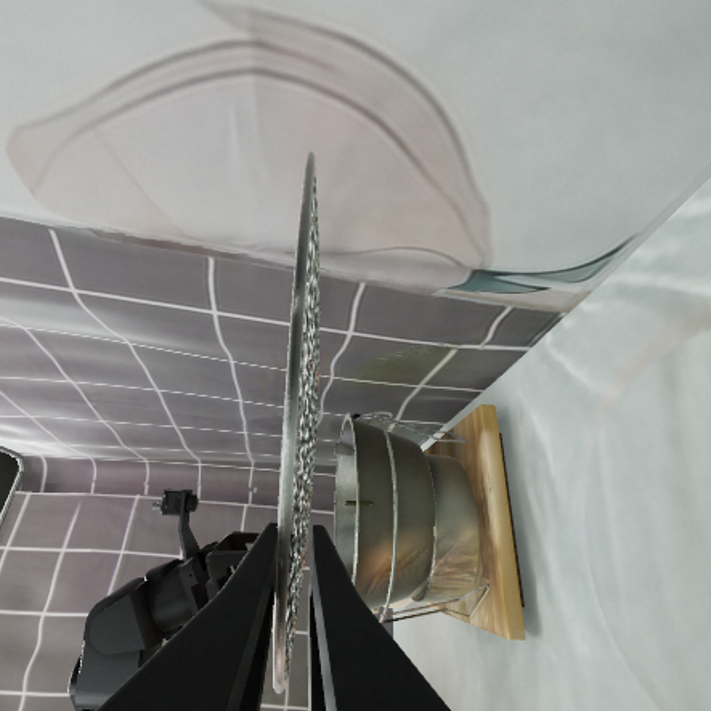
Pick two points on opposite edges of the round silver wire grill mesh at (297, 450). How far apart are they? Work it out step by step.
Real size ≈ 20.7 cm
Opposite edges: (283, 691), (315, 173)
Apparent size = sqrt((315 - 283)^2 + (691 - 173)^2) = 519 px
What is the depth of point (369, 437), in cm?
39.1
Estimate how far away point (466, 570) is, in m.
0.362
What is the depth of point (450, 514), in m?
0.365
